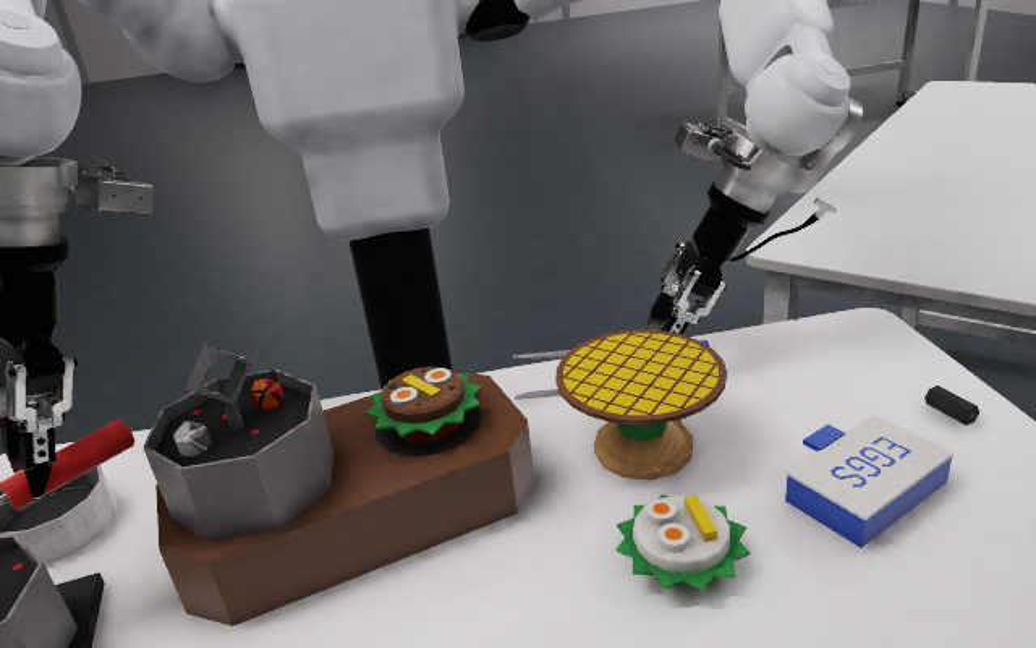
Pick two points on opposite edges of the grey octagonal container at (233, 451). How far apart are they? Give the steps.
True size: about 15.7 cm
Edge pixels: (155, 420), (329, 490)
Apparent size = sqrt((329 - 155)^2 + (490 - 420)^2) = 188 px
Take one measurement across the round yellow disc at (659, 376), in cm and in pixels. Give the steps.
True size: about 15.9 cm
Edge pixels: (555, 376), (726, 376)
Apparent size = 726 - 555 = 171 px
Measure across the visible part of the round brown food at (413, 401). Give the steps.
True size: about 9.3 cm
Edge pixels: (373, 406), (474, 396)
Apparent size = sqrt((474 - 373)^2 + (406 - 396)^2) = 101 px
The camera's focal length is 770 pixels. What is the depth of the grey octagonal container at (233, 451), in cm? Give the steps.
Distance from the camera = focal length * true size / apparent size = 770 * 15.7 / 188 = 64.3 cm
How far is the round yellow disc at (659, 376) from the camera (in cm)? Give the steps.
Distance from the camera = focal length * true size / apparent size = 770 * 15.9 / 171 = 71.6 cm
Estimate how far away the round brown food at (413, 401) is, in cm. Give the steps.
Distance from the camera = focal length * true size / apparent size = 770 * 9.3 / 101 = 70.9 cm
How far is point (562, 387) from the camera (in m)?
0.72
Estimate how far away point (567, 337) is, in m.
2.46
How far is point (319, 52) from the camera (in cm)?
100.5
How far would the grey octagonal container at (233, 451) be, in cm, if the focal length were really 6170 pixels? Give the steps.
Distance from the camera = focal length * true size / apparent size = 6170 * 15.7 / 188 = 515.3 cm
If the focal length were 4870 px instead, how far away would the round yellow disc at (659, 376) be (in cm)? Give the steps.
Distance from the camera = focal length * true size / apparent size = 4870 * 15.9 / 171 = 452.8 cm
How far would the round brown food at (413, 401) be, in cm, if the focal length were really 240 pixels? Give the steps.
Distance from the camera = focal length * true size / apparent size = 240 * 9.3 / 101 = 22.1 cm
